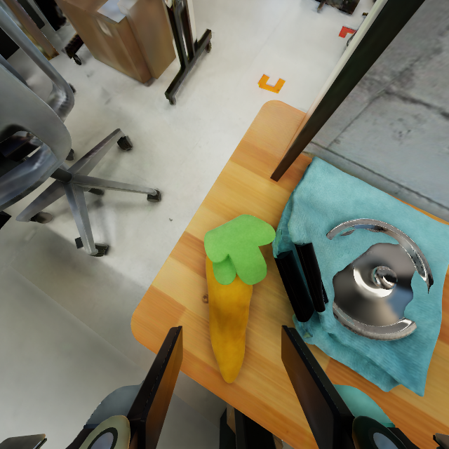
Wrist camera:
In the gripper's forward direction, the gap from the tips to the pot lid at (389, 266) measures 3.1 cm.
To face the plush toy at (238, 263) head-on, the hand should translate 0.6 cm right and 4.3 cm up.
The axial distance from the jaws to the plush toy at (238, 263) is 1.0 cm.
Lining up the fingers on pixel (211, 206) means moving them 1.8 cm left and 8.8 cm up.
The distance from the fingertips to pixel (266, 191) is 12.6 cm.
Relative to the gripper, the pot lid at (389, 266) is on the right.
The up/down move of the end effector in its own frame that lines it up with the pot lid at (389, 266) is 3.4 cm up.
